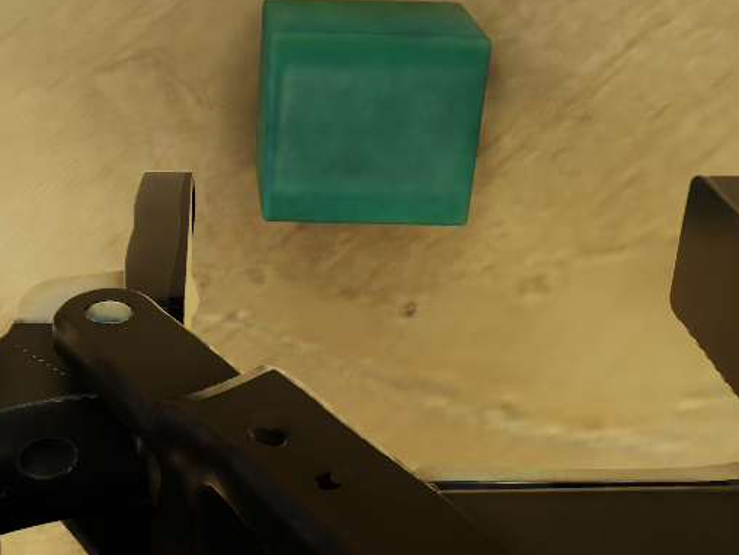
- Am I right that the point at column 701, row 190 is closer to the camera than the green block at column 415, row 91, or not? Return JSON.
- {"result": true}
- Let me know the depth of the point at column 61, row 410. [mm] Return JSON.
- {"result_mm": 110}
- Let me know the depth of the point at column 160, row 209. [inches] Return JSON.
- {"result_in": 5.6}
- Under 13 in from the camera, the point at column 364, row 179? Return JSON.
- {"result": true}
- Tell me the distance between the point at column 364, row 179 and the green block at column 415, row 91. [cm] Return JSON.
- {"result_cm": 1.9}
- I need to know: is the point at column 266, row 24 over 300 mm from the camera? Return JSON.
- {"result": false}
